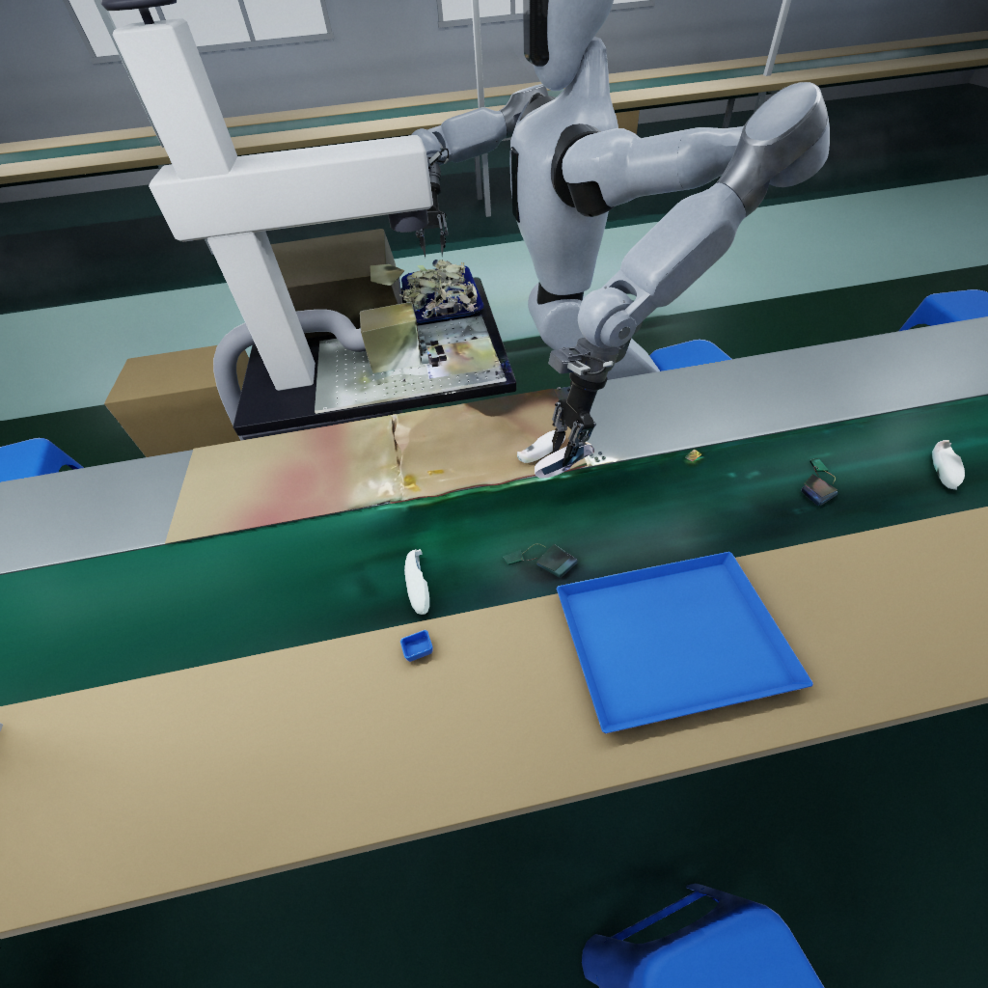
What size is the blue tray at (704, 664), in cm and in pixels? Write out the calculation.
True size ≈ 34.1 cm
Opposite edges: (579, 660), (771, 616)
Size in pixels = √((771 - 579)² + (660 - 616)²) = 197 px
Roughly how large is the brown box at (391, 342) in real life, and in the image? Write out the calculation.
True size ≈ 16.7 cm
Opposite edges: (385, 306), (396, 369)
Size in pixels = √((396 - 385)² + (369 - 306)²) = 64 px
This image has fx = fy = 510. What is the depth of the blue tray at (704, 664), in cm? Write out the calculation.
Distance = focal length · true size / size in pixels = 510 · 34.1 / 197 = 88.3 cm
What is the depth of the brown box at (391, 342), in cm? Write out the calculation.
Distance = focal length · true size / size in pixels = 510 · 16.7 / 64 = 133.1 cm
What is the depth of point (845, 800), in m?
1.28
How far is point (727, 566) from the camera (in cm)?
94.8
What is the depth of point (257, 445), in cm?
126.9
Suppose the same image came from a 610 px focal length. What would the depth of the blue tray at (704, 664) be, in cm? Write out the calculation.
Distance = focal length · true size / size in pixels = 610 · 34.1 / 197 = 105.6 cm
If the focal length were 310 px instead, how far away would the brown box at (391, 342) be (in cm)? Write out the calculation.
Distance = focal length · true size / size in pixels = 310 · 16.7 / 64 = 80.9 cm
